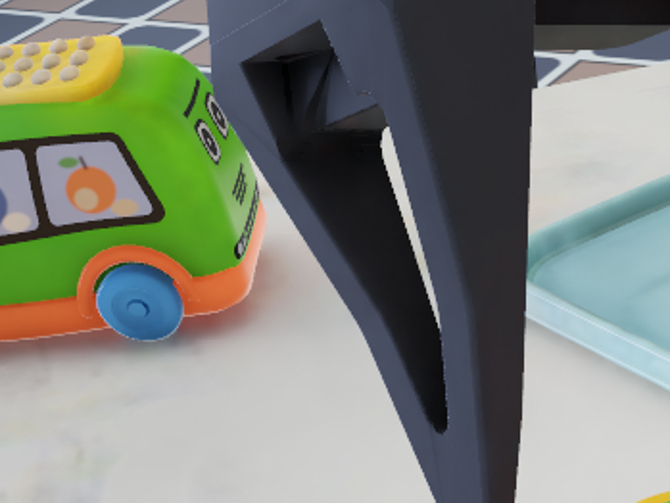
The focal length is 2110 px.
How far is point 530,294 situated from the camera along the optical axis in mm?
558

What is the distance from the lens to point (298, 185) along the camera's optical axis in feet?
0.995

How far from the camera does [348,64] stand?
0.897 ft

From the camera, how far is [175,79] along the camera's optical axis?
59.0 cm

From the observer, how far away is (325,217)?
11.88 inches

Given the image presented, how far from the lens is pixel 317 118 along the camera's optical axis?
302mm

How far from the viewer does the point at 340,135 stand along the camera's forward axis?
307 millimetres

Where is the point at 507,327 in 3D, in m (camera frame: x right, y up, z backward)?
(0.022, -0.010, -0.275)

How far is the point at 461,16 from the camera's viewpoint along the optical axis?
261 millimetres

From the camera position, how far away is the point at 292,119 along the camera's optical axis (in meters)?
0.304

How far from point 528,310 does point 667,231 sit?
5.7 centimetres

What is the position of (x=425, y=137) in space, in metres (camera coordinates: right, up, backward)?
(0.011, 0.014, -0.264)

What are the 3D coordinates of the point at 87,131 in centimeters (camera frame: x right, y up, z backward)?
(-6.5, 3.1, -56.7)
